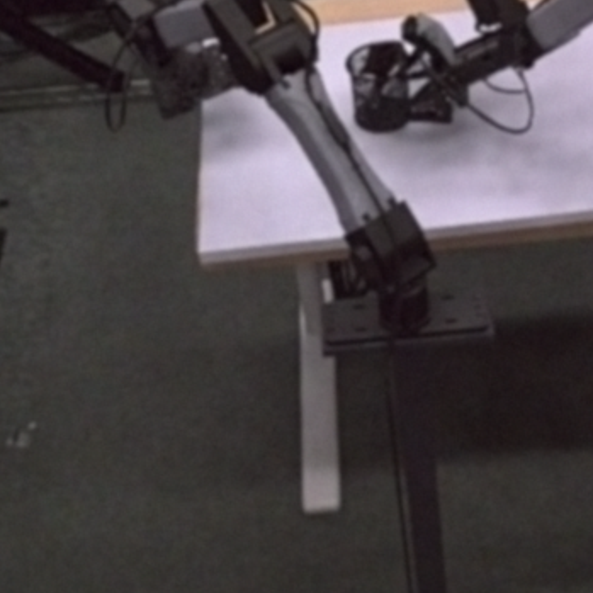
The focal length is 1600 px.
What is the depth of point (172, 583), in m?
2.473
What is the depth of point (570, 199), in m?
2.103
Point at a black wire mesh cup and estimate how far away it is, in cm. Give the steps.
Pixel: (384, 106)
Edges: (351, 88), (409, 90)
Apparent size = sqrt((409 - 351)^2 + (90 - 88)^2) = 58 px
Physical size: about 8.1 cm
Distance = focal length * physical size / apparent size = 1600 * 8.1 / 58 = 223.4 cm
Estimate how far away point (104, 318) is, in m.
2.947
